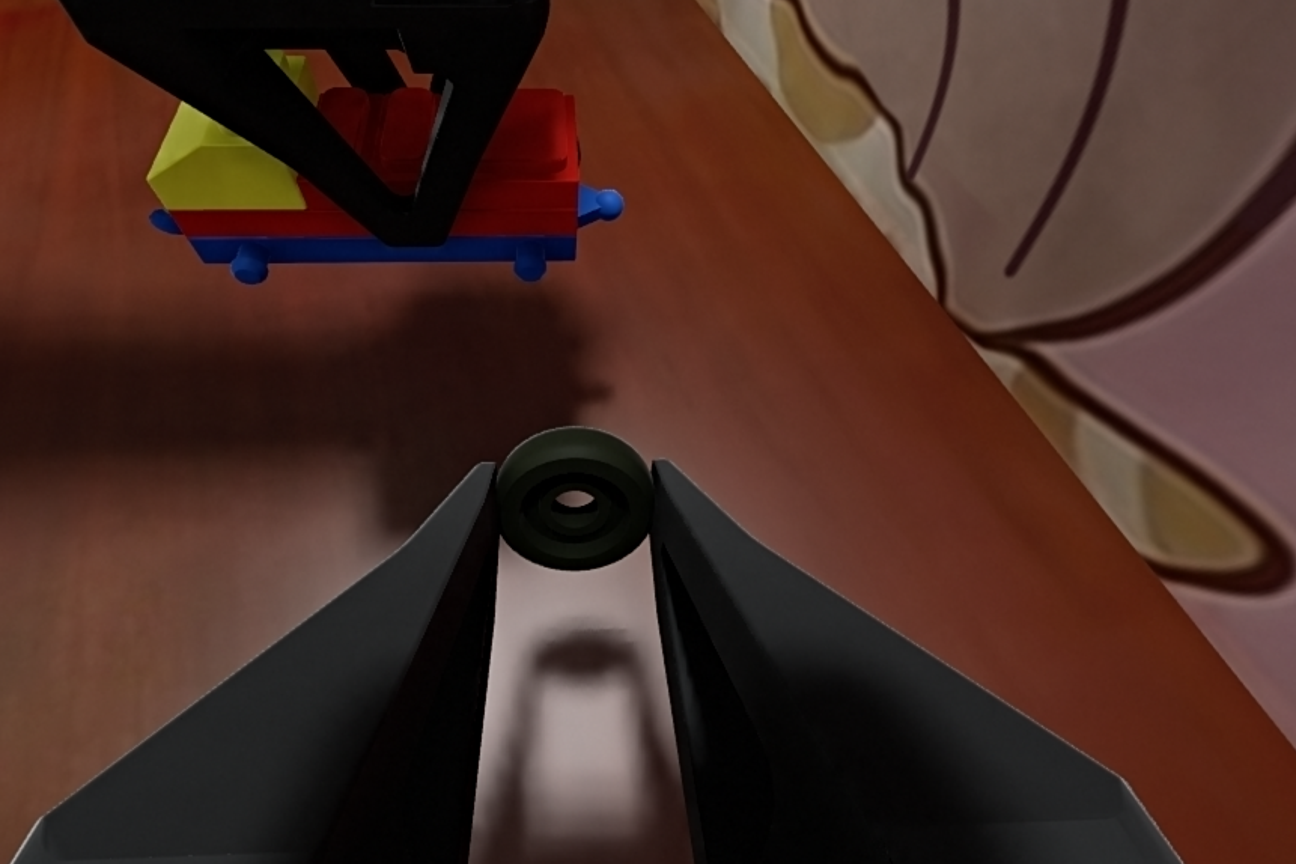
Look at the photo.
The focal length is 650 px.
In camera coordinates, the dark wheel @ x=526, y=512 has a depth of 11 cm.
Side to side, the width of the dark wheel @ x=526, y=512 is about 3 cm.
